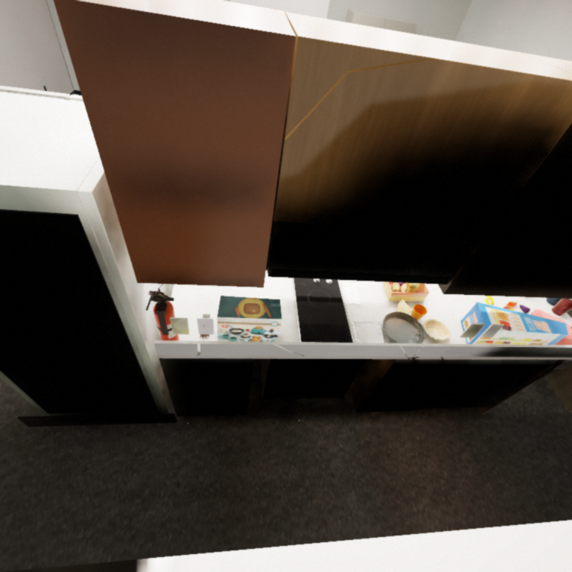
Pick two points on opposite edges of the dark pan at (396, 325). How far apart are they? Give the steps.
True size: about 22.6 cm
Edges: (382, 327), (422, 327)
Apparent size = 422 - 382 = 40 px
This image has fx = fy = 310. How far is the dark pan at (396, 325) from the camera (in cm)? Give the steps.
Distance = focal length * true size / apparent size = 310 * 22.6 / 40 = 175.2 cm
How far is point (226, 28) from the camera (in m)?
0.627
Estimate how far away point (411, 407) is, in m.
2.237
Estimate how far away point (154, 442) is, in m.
2.016
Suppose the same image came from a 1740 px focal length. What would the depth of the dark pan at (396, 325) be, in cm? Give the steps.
Distance = focal length * true size / apparent size = 1740 * 22.6 / 40 = 983.1 cm
